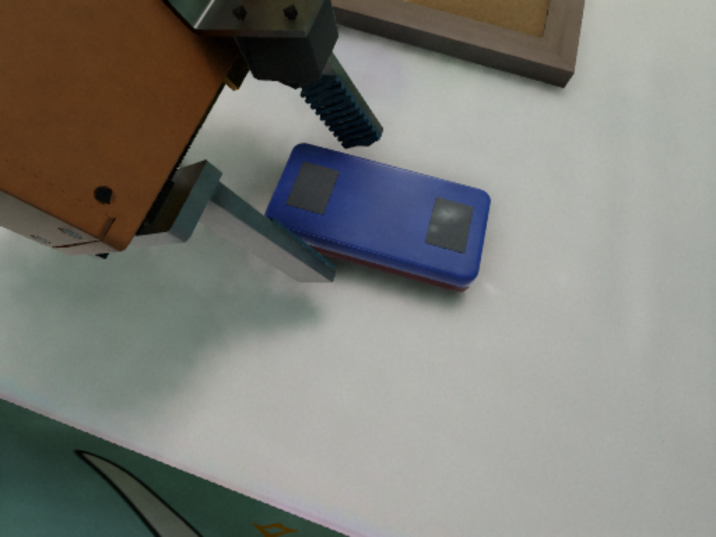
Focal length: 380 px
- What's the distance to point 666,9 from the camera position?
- roughly 30.4cm
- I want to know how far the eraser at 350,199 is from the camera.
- roughly 19.6cm
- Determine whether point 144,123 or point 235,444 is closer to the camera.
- point 144,123
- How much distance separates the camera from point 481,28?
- roughly 26.3cm
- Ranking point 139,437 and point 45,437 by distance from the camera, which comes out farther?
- point 45,437
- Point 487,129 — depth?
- roughly 24.8cm
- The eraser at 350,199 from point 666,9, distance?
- roughly 32.5cm
